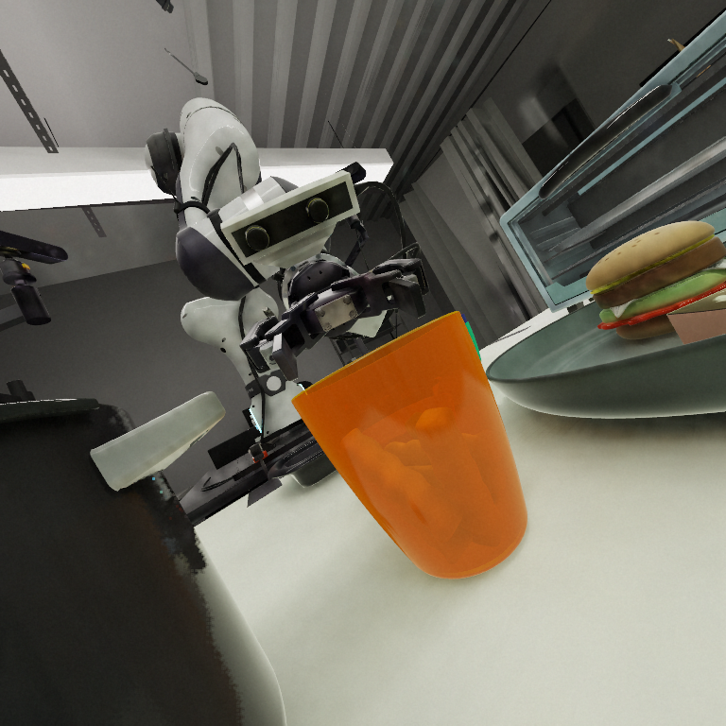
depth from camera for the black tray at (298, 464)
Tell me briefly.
Maybe 0.285 m.
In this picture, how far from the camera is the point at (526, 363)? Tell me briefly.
Depth: 0.248 m.
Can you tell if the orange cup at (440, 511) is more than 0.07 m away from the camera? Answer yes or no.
Yes.
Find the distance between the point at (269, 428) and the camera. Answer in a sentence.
The point at (269, 428) sits about 0.684 m away.
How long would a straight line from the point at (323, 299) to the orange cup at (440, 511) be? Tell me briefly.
approx 0.188 m
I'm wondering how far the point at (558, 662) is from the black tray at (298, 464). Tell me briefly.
Close to 0.252 m.
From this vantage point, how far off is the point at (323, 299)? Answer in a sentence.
It's about 0.234 m away.
